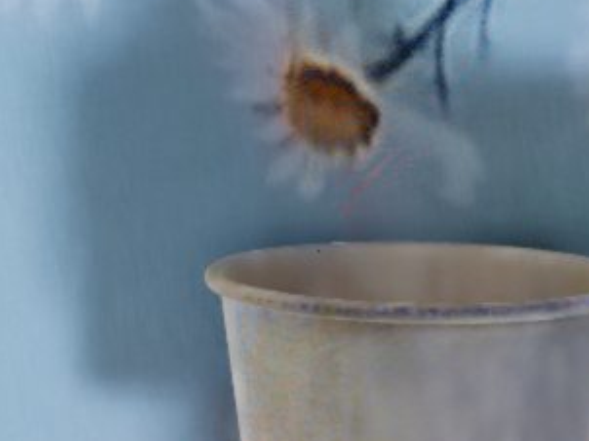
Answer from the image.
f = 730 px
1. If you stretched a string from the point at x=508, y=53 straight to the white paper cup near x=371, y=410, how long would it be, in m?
approx 0.104 m
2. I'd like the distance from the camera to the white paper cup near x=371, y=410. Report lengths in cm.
10.4 cm or so.
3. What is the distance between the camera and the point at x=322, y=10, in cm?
17.9 cm from the camera.
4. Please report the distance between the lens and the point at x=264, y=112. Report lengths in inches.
Its depth is about 7.1 in.
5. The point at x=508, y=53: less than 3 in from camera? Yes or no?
No
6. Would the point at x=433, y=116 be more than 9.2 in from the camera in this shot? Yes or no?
No
